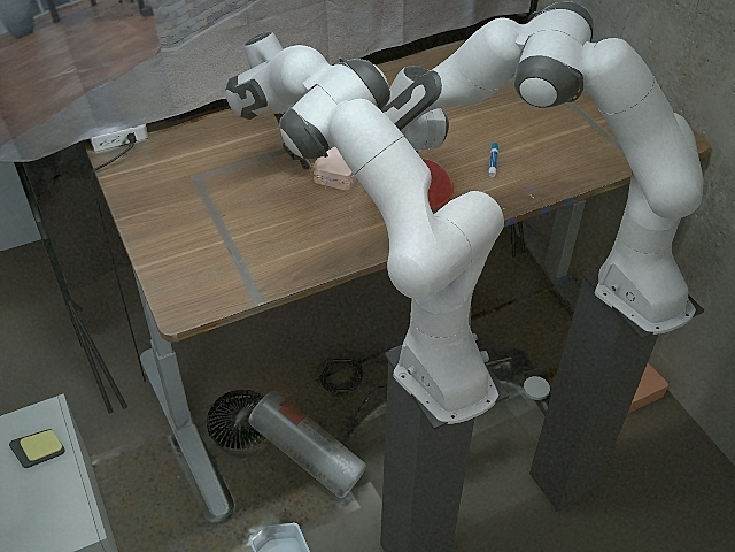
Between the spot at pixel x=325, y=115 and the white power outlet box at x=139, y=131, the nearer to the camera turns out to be the spot at pixel x=325, y=115.
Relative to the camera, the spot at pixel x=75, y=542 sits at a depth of 209cm.
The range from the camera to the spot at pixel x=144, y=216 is 206cm.
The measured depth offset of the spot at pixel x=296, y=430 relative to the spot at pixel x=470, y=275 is 91cm.
